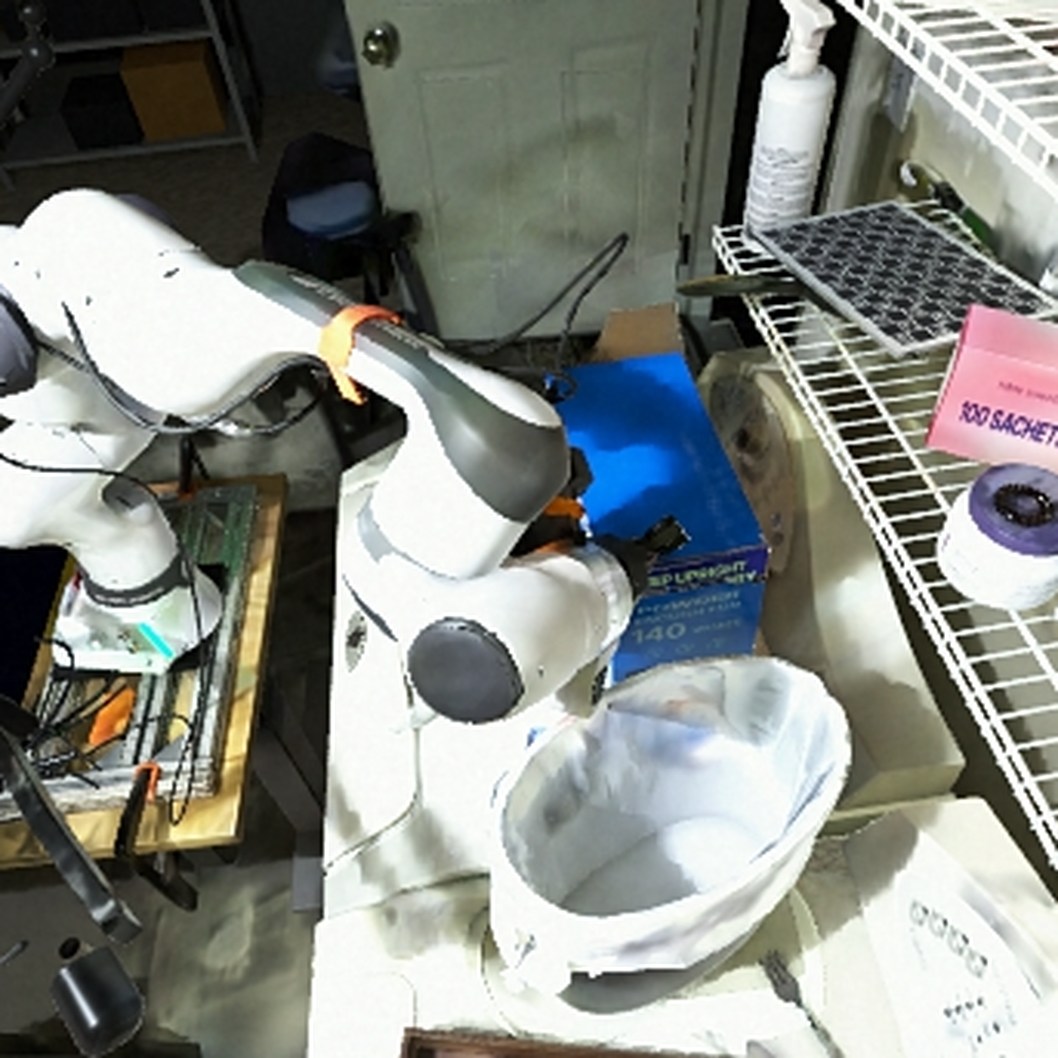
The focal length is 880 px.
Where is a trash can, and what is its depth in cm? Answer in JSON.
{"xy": [633, 899], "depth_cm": 86.9}
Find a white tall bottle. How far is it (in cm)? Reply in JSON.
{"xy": [772, 198], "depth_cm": 104.5}
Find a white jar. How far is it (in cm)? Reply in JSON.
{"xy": [976, 556], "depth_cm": 71.4}
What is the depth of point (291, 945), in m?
1.710
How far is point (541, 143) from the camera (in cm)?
222.4
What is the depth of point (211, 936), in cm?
172.5
